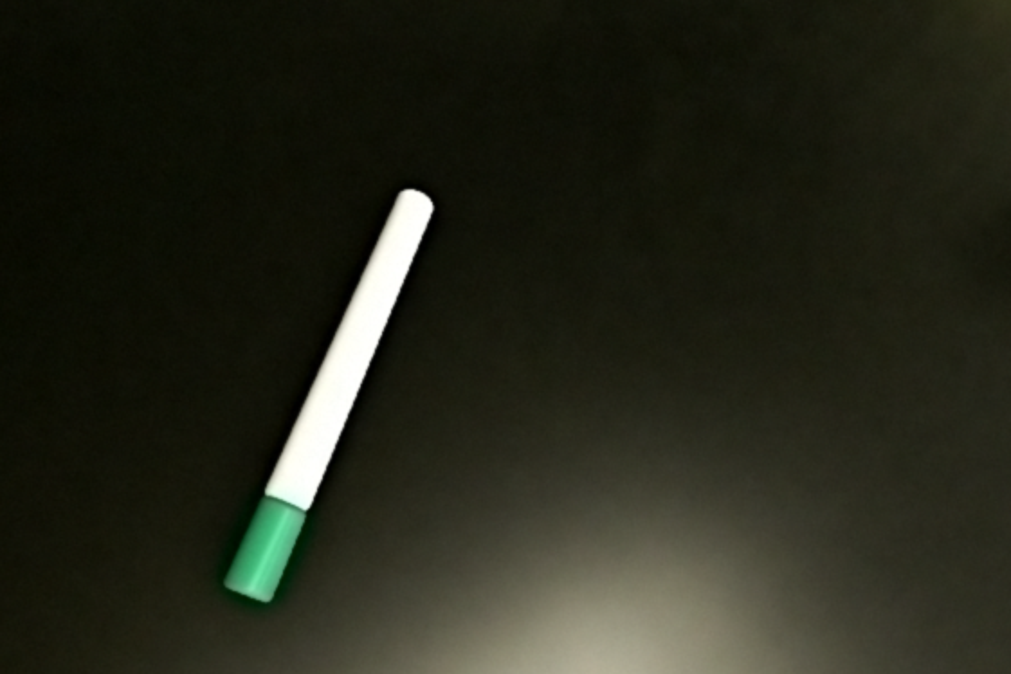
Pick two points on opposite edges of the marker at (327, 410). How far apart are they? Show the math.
Actual size ≈ 15.3 cm
Opposite edges: (245, 594), (425, 195)
Size in pixels = sqrt((425 - 245)^2 + (594 - 195)^2) = 438 px
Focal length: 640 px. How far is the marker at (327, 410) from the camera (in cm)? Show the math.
Distance from the camera = focal length * actual size / size in pixels = 640 * 15.3 / 438 = 22.4 cm
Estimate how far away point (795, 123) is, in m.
0.328
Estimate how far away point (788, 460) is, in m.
0.246
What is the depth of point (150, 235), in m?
0.247
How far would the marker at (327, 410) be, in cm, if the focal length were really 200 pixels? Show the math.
Distance from the camera = focal length * actual size / size in pixels = 200 * 15.3 / 438 = 7.0 cm
